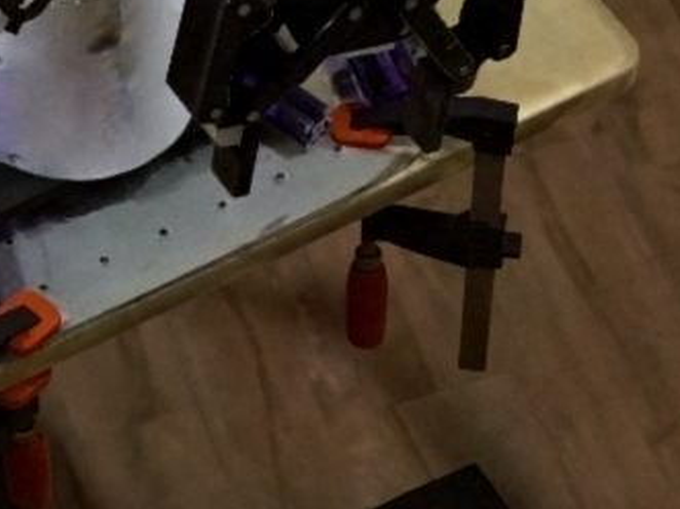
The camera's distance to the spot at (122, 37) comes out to 1.42 m.
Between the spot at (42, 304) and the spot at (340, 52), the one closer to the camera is the spot at (340, 52).
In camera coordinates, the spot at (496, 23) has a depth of 1.02 m.
